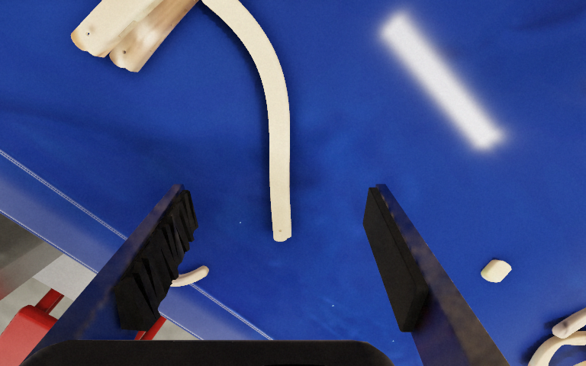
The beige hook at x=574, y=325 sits 22.4 centimeters from the gripper's fingertips.
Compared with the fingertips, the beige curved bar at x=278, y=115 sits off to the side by 0.2 centimeters left.
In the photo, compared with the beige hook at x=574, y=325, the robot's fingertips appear higher.
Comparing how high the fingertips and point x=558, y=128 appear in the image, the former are lower.
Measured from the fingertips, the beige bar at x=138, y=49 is 9.3 centimeters away.
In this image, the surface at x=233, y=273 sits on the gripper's left.
